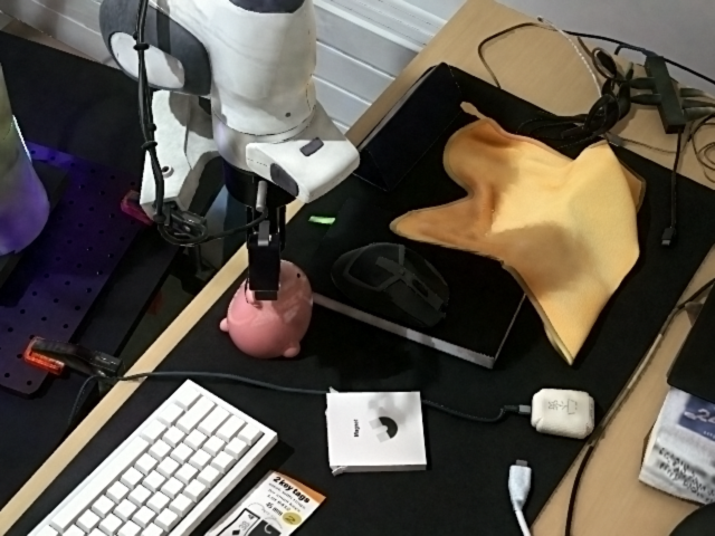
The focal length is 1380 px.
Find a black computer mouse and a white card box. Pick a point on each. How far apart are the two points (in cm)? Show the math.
Black computer mouse: at (387, 292), depth ≈ 139.4 cm
White card box: at (374, 422), depth ≈ 134.7 cm
Difference across the image ≈ 12.7 cm
Depth difference = 139.4 − 134.7 = 4.7 cm
Total distance = √(difference across the image² + depth difference²) = √(12.7² + 4.7²) = 13.5 cm
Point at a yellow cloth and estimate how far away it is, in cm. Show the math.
Pixel: (531, 226)
Edges: (443, 162), (625, 275)
Apparent span = √((625 − 443)² + (275 − 162)²) = 214 px
True span ≈ 24.6 cm
Distance from the camera = focal length × true span / apparent span = 1380 × 24.6 / 214 = 158.6 cm
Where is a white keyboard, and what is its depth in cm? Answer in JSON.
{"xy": [179, 463], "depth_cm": 128.8}
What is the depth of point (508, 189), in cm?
154.2
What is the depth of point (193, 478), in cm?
127.9
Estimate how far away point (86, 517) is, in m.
1.253
